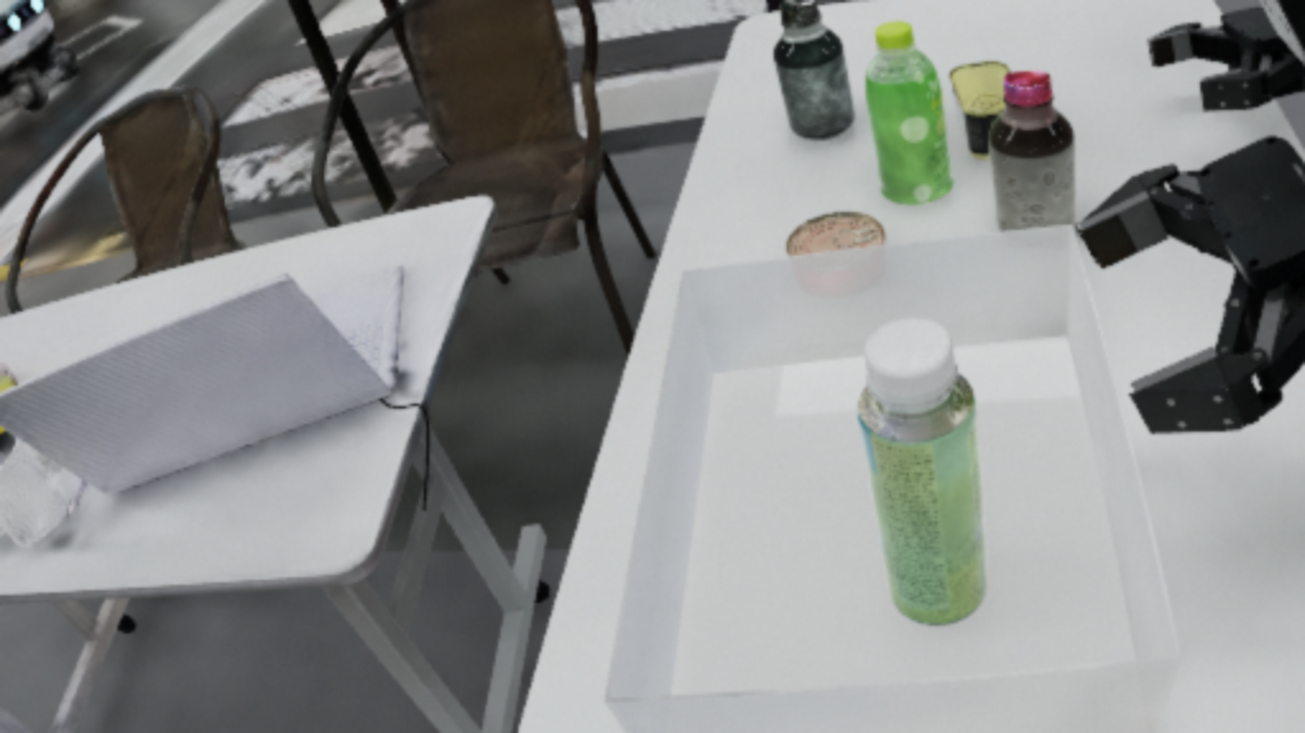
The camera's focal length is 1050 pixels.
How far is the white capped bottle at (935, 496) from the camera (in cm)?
51.1
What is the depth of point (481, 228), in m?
1.216
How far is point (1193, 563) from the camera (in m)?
0.557
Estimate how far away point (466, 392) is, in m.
2.122
